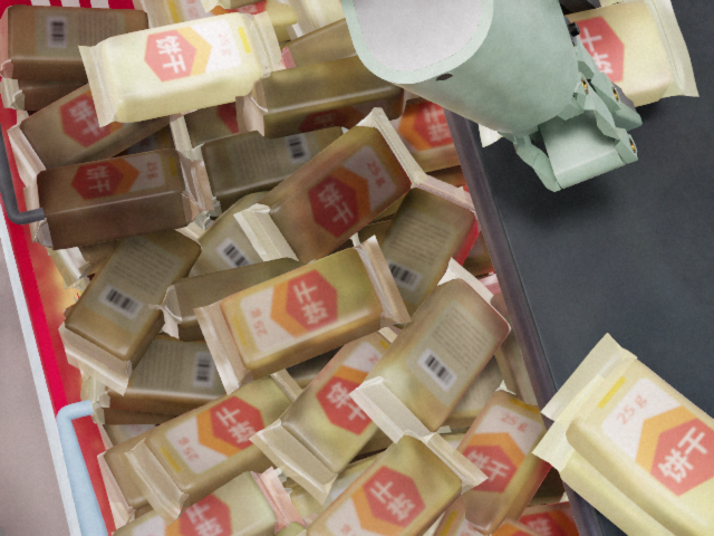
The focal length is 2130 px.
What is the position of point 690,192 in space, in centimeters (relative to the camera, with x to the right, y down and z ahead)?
(13.0, -2.9, 83.0)

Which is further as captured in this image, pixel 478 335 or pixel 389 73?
pixel 478 335

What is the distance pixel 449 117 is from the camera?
0.85 metres

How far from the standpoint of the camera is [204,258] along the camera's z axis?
3.171 feet

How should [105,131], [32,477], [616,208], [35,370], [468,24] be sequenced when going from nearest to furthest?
1. [468,24]
2. [616,208]
3. [105,131]
4. [35,370]
5. [32,477]

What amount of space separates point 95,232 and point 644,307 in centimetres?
27.3

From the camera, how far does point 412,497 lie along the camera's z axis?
0.92 metres

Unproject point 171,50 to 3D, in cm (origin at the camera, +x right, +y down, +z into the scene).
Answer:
(-8.5, -9.9, 96.9)

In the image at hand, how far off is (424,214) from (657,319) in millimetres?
198

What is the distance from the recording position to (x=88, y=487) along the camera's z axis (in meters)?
0.88

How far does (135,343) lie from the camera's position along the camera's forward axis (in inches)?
37.23

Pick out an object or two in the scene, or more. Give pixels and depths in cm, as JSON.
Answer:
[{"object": "yellow snack packet", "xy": [158, 89], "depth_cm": 96.0}, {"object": "loose yellow packet", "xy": [652, 448], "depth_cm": 73.9}]

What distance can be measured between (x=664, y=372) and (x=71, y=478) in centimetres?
25.3

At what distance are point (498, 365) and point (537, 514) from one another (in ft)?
0.24

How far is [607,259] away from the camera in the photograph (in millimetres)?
817

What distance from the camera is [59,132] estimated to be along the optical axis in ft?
3.22

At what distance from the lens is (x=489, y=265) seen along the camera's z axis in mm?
1024
